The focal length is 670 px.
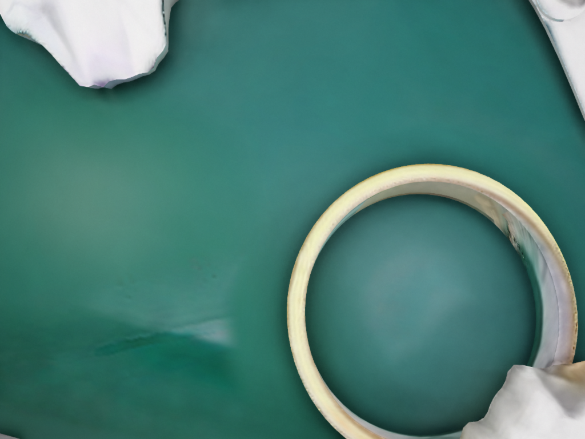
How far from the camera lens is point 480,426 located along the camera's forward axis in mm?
181

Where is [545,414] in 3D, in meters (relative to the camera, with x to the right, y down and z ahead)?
(0.068, 0.052, 0.179)

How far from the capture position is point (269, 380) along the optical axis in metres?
0.21

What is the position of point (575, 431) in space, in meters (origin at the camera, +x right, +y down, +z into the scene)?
(0.074, 0.056, 0.175)

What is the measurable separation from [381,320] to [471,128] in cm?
7.0

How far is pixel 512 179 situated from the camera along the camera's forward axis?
219mm

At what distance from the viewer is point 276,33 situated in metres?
0.23

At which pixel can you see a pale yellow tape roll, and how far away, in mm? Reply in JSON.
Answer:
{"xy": [545, 352], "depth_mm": 199}

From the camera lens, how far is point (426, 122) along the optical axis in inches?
8.77

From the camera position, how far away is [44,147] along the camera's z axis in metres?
0.23

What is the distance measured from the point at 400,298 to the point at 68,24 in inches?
5.31

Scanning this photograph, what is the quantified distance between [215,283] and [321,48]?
8.7 cm

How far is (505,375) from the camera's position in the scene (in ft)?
0.69

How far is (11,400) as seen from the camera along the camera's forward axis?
0.698 ft
